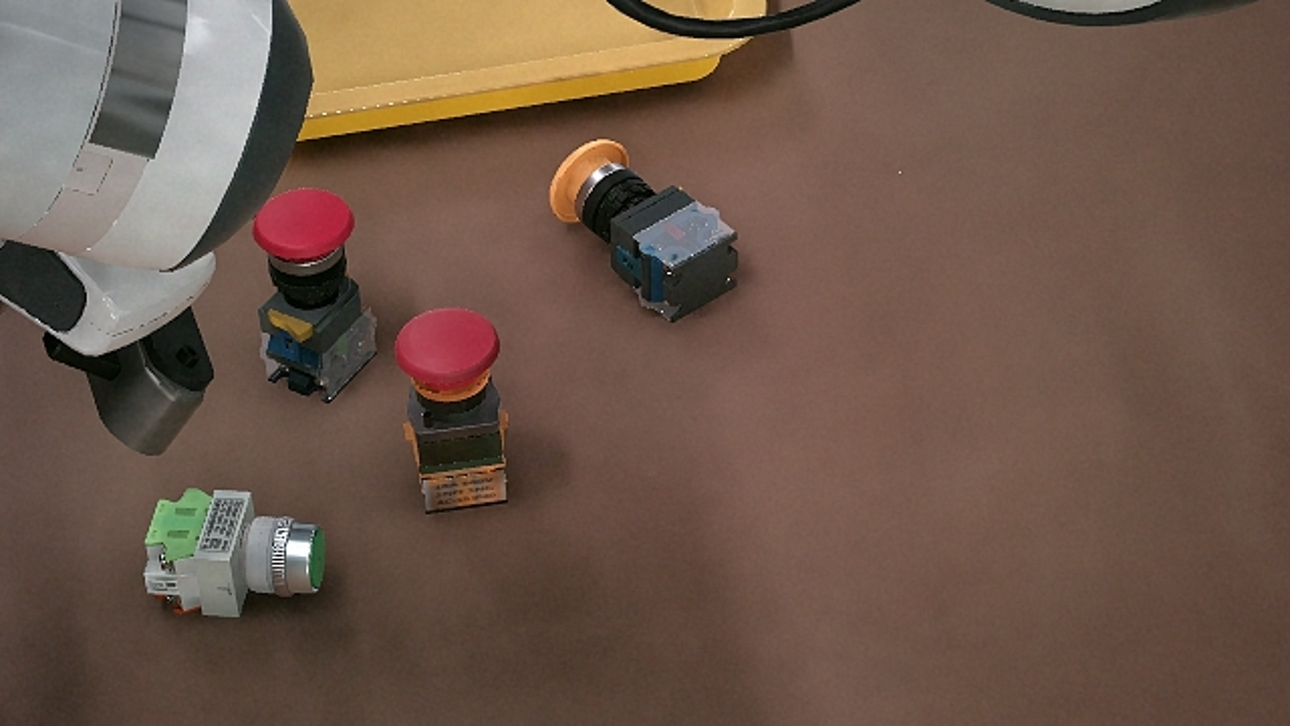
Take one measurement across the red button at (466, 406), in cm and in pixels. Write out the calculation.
True size ≈ 3.5 cm
Endpoints: (407, 414), (500, 403)
Apparent size = √((500 - 407)² + (414 - 403)²) = 94 px
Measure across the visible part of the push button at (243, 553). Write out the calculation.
True size ≈ 6.5 cm
Endpoints: (147, 548), (324, 559)
Apparent size = √((324 - 147)² + (559 - 548)²) = 177 px
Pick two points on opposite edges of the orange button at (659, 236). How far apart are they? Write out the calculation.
True size ≈ 8.3 cm
Endpoints: (575, 151), (717, 296)
Apparent size = √((717 - 575)² + (296 - 151)²) = 203 px
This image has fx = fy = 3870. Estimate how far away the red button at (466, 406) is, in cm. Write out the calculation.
Distance from the camera = focal length × true size / apparent size = 3870 × 3.5 / 94 = 144.1 cm
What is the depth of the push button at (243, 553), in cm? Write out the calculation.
Distance from the camera = focal length × true size / apparent size = 3870 × 6.5 / 177 = 142.1 cm
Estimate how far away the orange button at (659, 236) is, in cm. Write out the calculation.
Distance from the camera = focal length × true size / apparent size = 3870 × 8.3 / 203 = 158.2 cm
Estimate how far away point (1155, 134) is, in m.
1.61
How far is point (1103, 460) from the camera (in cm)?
146.3
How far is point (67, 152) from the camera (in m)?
1.03
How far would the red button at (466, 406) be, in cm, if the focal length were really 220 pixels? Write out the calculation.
Distance from the camera = focal length × true size / apparent size = 220 × 3.5 / 94 = 8.2 cm
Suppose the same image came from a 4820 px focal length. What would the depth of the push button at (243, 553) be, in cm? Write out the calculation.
Distance from the camera = focal length × true size / apparent size = 4820 × 6.5 / 177 = 177.0 cm
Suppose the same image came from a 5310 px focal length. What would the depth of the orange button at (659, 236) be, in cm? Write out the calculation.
Distance from the camera = focal length × true size / apparent size = 5310 × 8.3 / 203 = 217.1 cm
